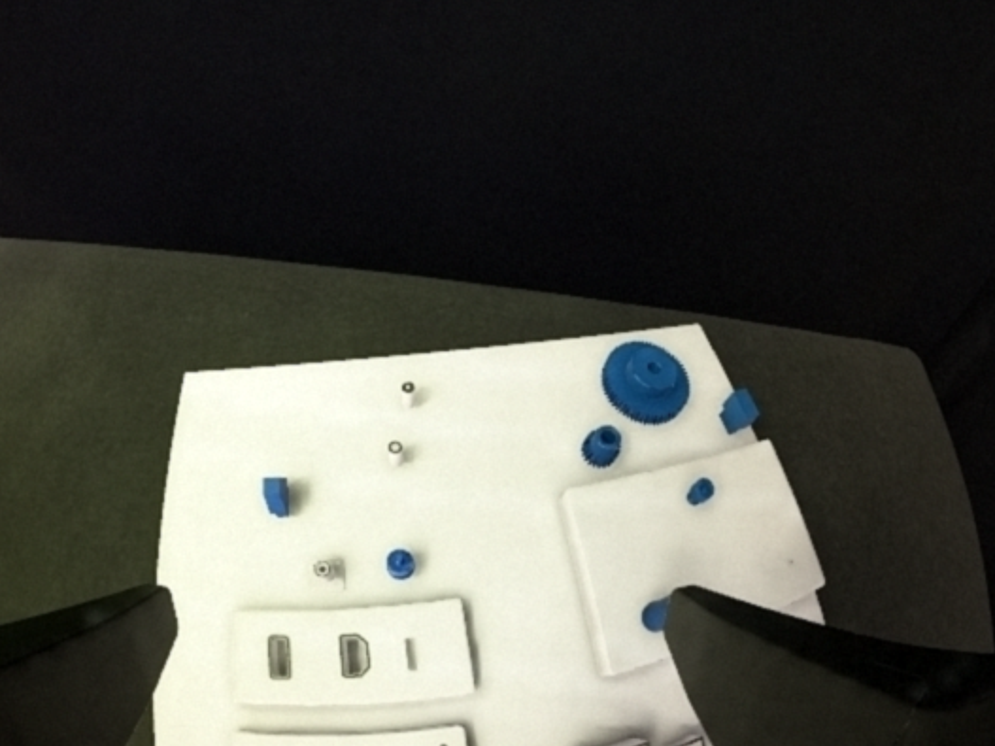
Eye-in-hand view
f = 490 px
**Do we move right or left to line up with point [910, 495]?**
Right.

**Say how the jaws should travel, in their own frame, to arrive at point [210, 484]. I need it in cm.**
12.6 cm to the left, 4.8 cm down and 18.9 cm forward.

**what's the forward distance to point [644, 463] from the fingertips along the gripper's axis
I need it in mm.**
Approximately 200 mm.

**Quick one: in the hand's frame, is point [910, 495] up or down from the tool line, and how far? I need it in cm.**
9.1 cm down.

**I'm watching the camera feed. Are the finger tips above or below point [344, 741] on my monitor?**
Above.

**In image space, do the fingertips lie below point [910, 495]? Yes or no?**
Yes.

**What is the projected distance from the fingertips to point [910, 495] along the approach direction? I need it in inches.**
Approximately 6.4 in.

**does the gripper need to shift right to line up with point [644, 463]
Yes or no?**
Yes.

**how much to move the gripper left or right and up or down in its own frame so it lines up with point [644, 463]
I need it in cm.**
13.3 cm to the right and 3.9 cm down.

